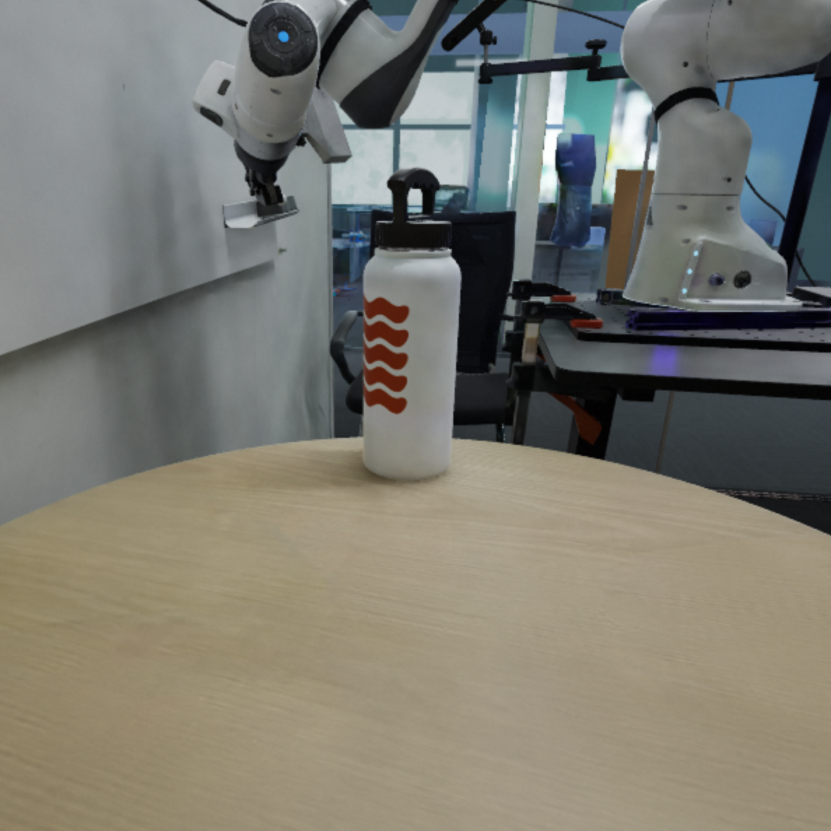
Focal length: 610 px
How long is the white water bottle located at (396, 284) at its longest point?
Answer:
The maximum extent of the white water bottle located at (396, 284) is roughly 21.5 cm.
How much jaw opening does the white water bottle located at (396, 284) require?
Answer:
The real width of the white water bottle located at (396, 284) is roughly 8.7 cm.
